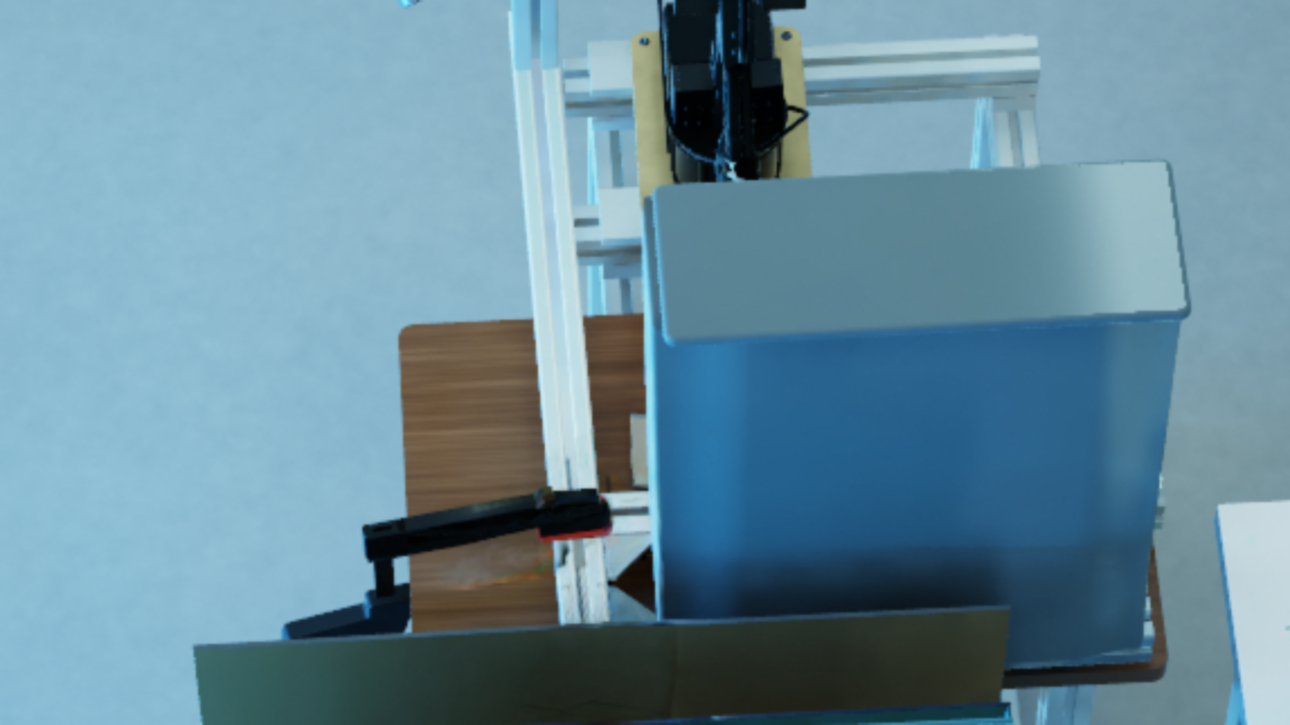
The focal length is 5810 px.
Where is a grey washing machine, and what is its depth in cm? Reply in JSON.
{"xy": [915, 462], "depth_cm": 436.6}
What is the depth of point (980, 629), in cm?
449.3
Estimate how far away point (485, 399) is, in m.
4.778
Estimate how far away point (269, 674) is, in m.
4.503
